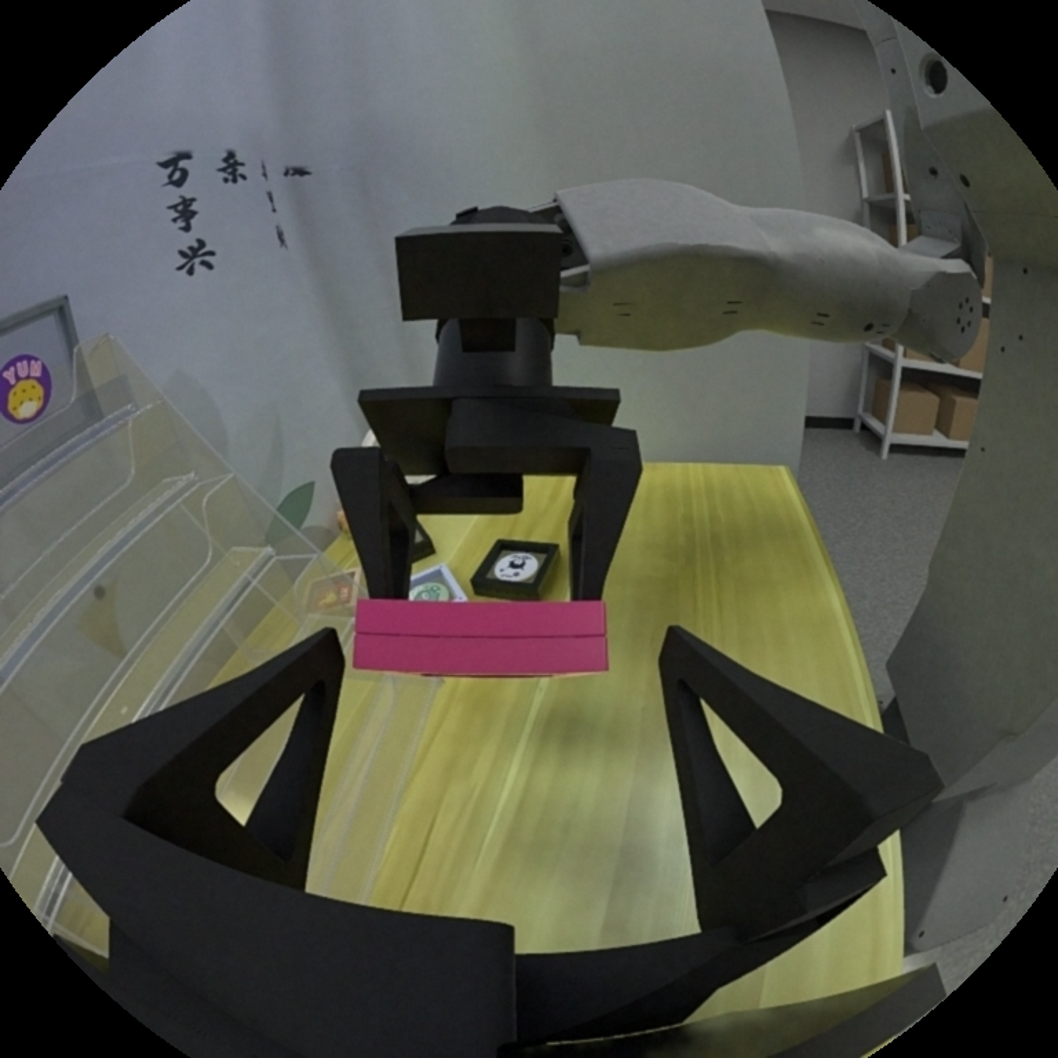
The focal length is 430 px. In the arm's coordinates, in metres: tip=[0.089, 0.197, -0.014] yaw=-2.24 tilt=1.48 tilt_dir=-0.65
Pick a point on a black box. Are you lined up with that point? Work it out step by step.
Black box: pixel (499, 577)
Going straight down, the gripper lands at: (503, 660)
Error right in the image ~ -0.044 m
Error up in the image ~ 0.238 m
Image right, in the arm's axes = (cos(yaw), sin(yaw)) = (cos(-2.24), sin(-2.24)) = (-0.620, -0.784)
Image up, in the arm's axes = (-sin(yaw), cos(yaw)) = (0.784, -0.620)
Move = error right * image right + error up * image up = -0.044 * (-0.620, -0.784) + 0.238 * (0.784, -0.620) = (0.214, -0.113) m
Target = tip + move = (0.089, 0.197) + (0.214, -0.113) = (0.303, 0.084) m
Distance to move = sqrt(0.214**2 + (-0.113)**2) = 0.242 m
Lined up (within 0.02 m)? 0.242 >= 0.02, so no
